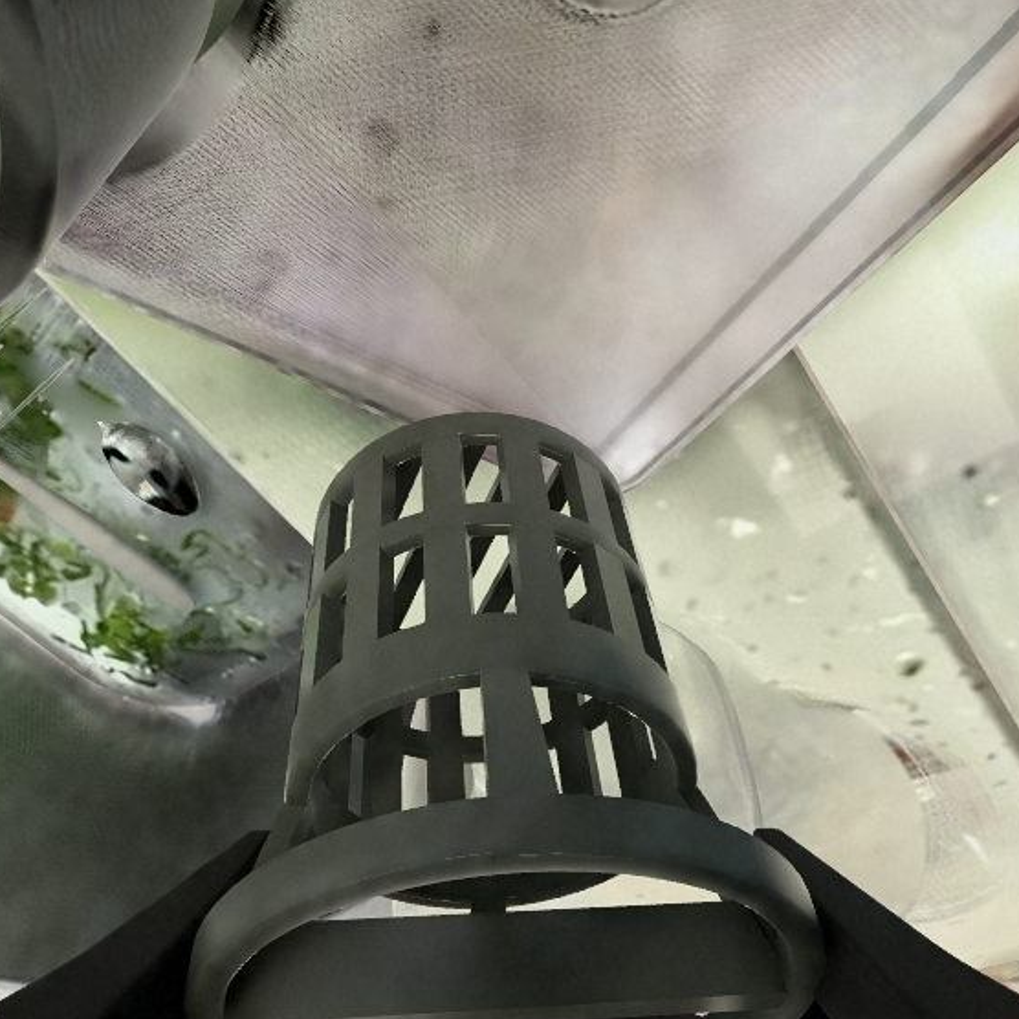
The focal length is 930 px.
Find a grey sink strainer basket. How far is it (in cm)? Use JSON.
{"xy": [556, 838], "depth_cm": 6.7}
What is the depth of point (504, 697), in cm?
8.4
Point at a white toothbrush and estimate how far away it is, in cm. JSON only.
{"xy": [98, 530], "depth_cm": 42.2}
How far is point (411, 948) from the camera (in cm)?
8.9
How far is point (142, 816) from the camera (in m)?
0.448
